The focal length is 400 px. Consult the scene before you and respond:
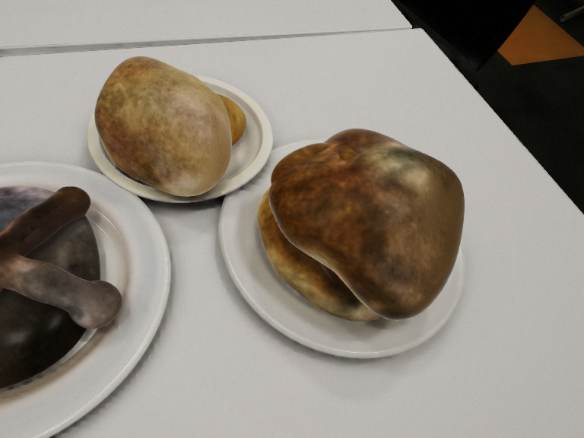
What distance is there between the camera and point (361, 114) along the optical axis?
0.404 meters

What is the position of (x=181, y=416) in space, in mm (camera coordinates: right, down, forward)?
(-63, 112, 227)

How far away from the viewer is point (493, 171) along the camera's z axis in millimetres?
392

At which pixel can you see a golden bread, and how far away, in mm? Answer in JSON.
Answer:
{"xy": [166, 117], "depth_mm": 256}

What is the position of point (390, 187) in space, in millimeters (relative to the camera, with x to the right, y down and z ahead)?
(54, -17, 221)

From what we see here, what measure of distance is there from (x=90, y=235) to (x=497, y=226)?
0.323 metres

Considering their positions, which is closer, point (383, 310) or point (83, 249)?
point (383, 310)

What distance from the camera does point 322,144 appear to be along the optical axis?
0.265m

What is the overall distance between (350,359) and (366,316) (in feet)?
0.099

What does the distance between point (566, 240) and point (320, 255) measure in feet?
0.863

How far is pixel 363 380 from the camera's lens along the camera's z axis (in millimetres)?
257

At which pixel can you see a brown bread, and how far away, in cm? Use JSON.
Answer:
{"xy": [401, 211], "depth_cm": 21.6}

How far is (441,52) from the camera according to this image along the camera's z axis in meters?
0.497

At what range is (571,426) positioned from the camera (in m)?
0.265

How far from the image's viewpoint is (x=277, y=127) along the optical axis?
1.219 feet

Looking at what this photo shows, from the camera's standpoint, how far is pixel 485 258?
0.330 meters

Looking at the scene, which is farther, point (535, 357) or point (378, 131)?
point (378, 131)

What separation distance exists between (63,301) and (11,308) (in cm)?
2.9

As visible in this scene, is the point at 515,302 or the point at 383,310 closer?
the point at 383,310
